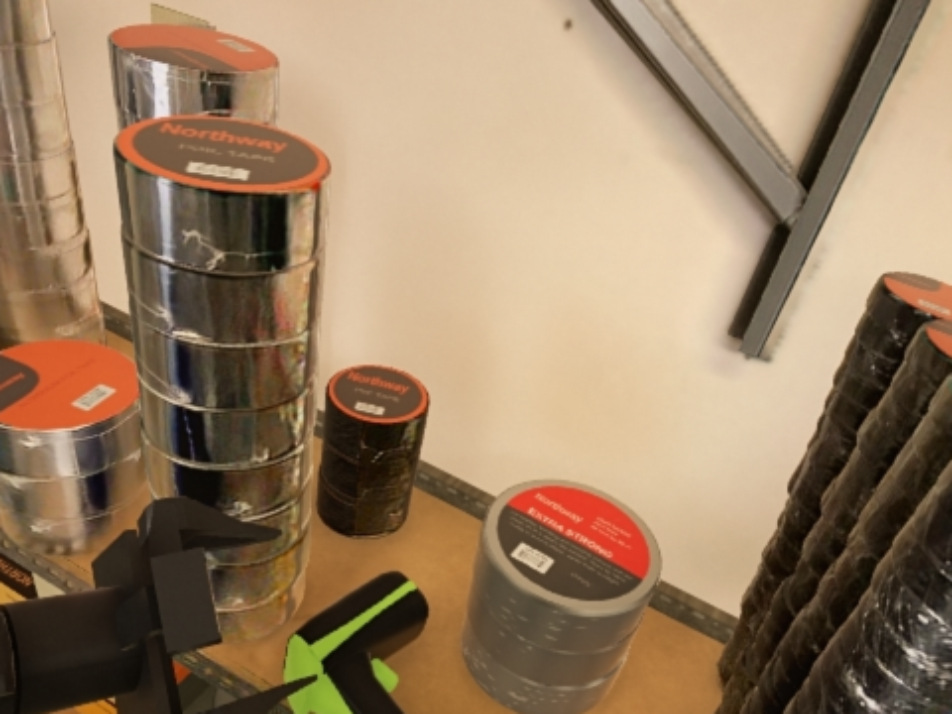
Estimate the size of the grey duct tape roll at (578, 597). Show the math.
Physical size ~ 14.3 cm
Edge pixels: (482, 524), (646, 606)
Size in pixels = sqrt((646 - 482)**2 + (606 - 524)**2) = 183 px
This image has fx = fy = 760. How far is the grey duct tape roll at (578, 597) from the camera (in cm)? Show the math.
Distance from the camera = focal length * physical size / size in pixels = 760 * 14.3 / 183 = 59.4 cm
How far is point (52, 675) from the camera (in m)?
0.36
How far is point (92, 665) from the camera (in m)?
0.37
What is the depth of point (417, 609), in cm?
64.6
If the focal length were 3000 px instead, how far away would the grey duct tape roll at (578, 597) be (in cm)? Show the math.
Distance from the camera = focal length * physical size / size in pixels = 3000 * 14.3 / 183 = 234.4 cm
